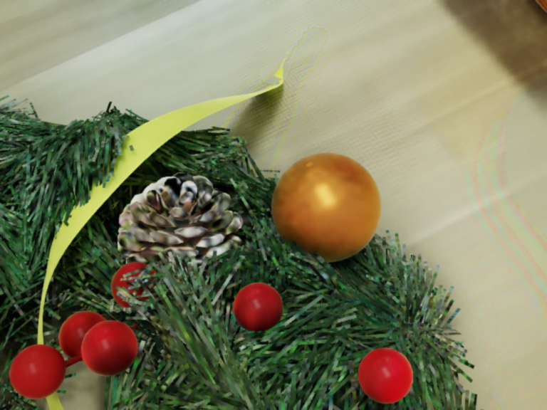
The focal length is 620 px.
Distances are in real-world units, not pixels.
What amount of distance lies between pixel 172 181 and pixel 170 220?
1.4 cm

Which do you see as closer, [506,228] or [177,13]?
[506,228]

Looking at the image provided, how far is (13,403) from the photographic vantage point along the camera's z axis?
0.860 ft

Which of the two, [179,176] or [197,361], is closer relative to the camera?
[197,361]

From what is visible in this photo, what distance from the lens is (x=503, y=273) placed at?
266 millimetres

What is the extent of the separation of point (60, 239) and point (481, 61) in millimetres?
219

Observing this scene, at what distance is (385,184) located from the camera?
0.943 ft

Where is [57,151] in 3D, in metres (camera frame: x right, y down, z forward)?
(-0.084, -0.021, 0.238)

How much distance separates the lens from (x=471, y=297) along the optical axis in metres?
0.264

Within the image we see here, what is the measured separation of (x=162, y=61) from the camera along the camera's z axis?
0.326 meters

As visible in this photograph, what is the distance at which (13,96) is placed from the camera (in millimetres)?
325

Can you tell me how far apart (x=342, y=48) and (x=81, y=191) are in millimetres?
164

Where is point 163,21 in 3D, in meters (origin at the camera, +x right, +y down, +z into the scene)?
(-0.060, -0.100, 0.336)

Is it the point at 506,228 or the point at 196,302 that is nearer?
the point at 196,302

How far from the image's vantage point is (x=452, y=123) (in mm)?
297

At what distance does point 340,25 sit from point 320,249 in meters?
0.163

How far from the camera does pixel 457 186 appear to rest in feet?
0.932
